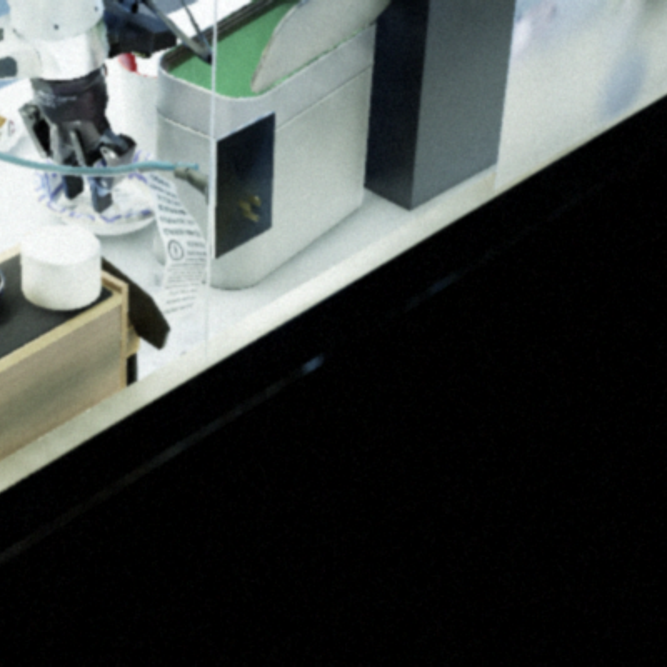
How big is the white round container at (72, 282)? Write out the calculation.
Physical span ≈ 6.2 cm
Edge pixels: (21, 267), (100, 267)
Span in pixels = 100 - 21 = 79 px
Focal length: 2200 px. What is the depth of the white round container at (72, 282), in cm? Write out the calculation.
Distance = focal length × physical span / span in pixels = 2200 × 6.2 / 79 = 172.7 cm
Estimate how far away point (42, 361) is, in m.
1.742
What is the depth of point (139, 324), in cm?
184.3
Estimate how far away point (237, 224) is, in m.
1.819
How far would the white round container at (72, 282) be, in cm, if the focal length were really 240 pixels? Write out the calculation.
Distance = focal length × physical span / span in pixels = 240 × 6.2 / 79 = 18.8 cm
